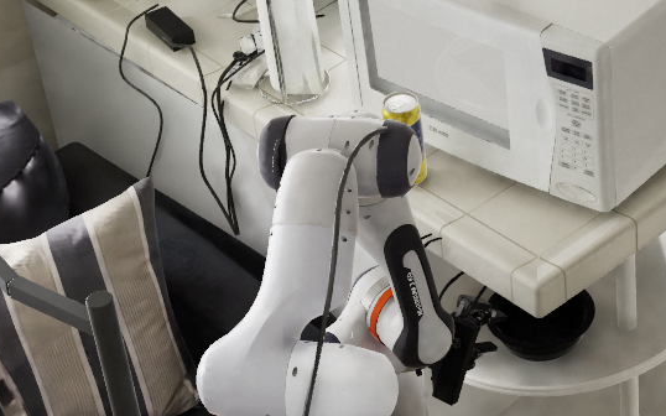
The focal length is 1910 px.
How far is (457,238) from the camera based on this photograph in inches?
113.40

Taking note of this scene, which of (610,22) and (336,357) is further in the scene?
(610,22)

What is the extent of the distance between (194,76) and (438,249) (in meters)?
0.623

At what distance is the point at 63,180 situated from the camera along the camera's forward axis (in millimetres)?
3581

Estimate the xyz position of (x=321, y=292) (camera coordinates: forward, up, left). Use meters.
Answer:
(2.373, -0.105, 0.015)

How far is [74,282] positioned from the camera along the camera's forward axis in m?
3.201

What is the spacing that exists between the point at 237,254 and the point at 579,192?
2.594 feet

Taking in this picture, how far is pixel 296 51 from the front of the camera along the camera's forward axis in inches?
124.57

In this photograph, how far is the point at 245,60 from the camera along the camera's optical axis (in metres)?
3.256

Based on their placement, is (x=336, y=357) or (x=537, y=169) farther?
(x=537, y=169)

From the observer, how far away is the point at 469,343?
2883 millimetres

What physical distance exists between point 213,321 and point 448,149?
1.856ft

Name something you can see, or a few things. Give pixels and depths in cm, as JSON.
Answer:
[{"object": "black power adapter", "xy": [177, 29], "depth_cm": 338.2}]

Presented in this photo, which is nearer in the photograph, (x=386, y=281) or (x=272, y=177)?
(x=272, y=177)

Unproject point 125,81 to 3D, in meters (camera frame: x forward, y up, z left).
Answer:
(3.491, 0.231, 0.377)

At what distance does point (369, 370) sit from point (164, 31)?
1213 mm

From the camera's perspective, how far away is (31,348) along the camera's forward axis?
321.0 cm

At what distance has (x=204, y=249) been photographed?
344.7 centimetres
